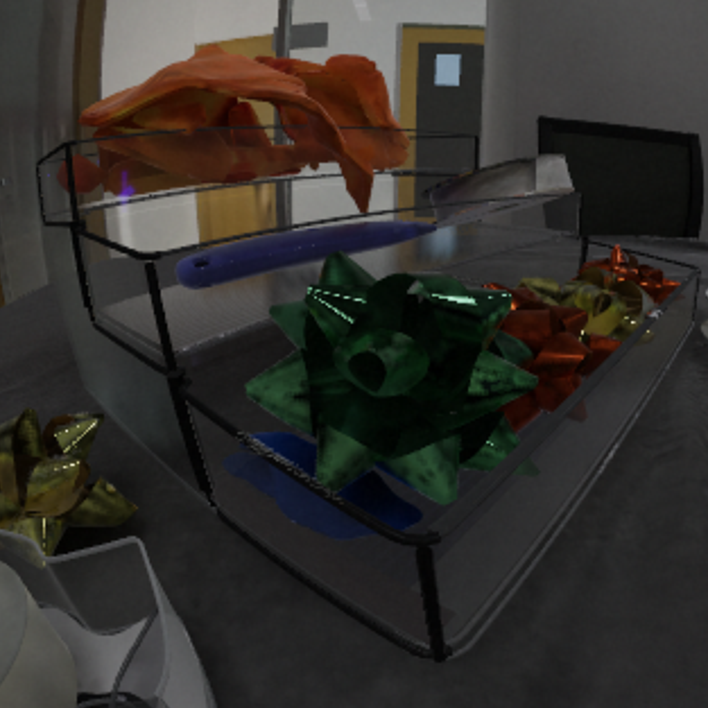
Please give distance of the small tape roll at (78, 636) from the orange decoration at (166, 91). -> The distance of the small tape roll at (78, 636) from the orange decoration at (166, 91) is about 17.3 cm.
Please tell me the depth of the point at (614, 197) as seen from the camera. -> Measured from the camera, the point at (614, 197) is 107.3 cm away.
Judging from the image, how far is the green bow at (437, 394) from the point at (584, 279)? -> The estimated distance from the point at (584, 279) to the green bow at (437, 394) is 12.1 cm.
